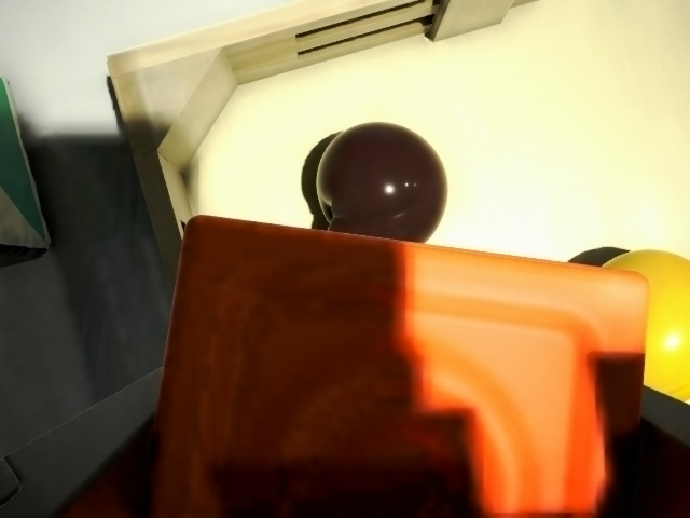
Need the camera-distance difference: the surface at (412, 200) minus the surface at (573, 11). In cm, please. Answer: Around -5.6 cm
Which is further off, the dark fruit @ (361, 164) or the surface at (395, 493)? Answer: The dark fruit @ (361, 164)
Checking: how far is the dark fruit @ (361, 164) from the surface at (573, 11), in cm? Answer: Around 12.9 cm
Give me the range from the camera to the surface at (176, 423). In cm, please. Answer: Around 8.2 cm
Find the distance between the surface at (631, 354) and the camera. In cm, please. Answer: Around 8.5 cm
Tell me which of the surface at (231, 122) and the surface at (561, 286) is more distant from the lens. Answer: The surface at (231, 122)
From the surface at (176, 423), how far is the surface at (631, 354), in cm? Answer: Around 5.0 cm
